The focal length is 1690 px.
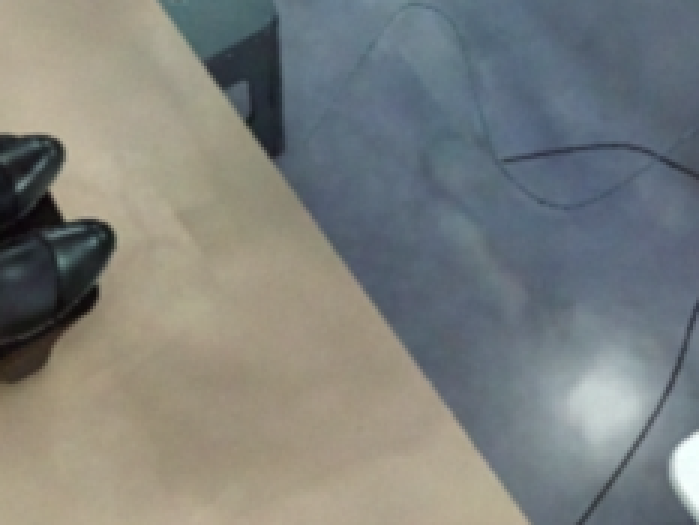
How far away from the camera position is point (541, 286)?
289.8cm

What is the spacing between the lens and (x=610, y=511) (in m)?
2.783

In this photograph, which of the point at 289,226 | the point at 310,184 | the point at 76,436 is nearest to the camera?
the point at 76,436

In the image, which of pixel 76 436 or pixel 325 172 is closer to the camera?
pixel 76 436

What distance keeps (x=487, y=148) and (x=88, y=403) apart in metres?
1.356

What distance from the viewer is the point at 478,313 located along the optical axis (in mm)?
2860

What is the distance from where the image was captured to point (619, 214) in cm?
297.3

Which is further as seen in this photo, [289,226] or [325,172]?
[325,172]

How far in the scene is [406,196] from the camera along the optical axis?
291.0 centimetres

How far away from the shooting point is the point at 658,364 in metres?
2.888

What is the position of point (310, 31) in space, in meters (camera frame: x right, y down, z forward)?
(-0.069, -0.410, 2.989)

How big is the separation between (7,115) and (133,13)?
0.195 metres

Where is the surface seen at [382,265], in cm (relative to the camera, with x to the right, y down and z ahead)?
(5.5, 0.5, 285.8)

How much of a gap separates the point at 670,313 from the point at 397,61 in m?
0.640

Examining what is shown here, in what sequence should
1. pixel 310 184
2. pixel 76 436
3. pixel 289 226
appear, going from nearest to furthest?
pixel 76 436 → pixel 289 226 → pixel 310 184

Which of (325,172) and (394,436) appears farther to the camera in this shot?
(325,172)

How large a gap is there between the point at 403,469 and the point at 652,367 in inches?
46.00

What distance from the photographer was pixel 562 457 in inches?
110.20

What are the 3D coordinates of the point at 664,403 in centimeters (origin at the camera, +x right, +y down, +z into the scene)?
(52.0, 23.2, 286.5)

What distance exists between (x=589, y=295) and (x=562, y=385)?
170 mm

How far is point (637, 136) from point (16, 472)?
1621 millimetres

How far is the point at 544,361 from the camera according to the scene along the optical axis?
285.2cm

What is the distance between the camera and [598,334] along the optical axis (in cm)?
288.7
